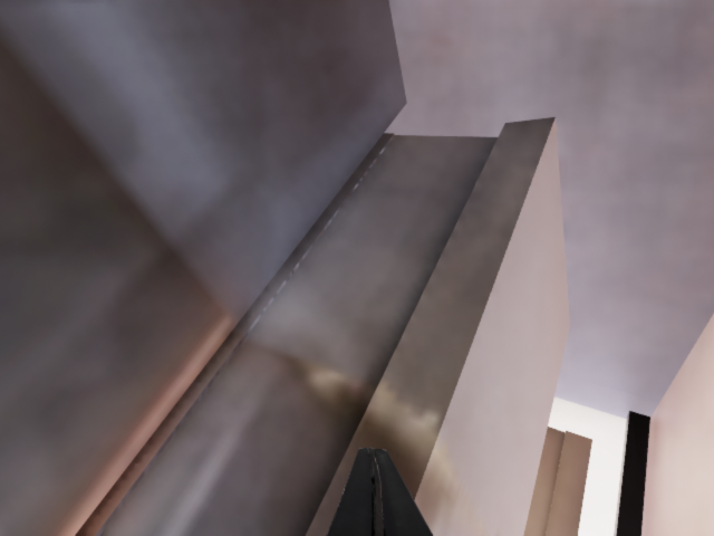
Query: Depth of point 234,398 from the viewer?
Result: 185 mm
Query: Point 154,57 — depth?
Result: 144 mm
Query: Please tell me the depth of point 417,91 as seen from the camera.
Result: 601 mm
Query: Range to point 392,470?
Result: 87 mm
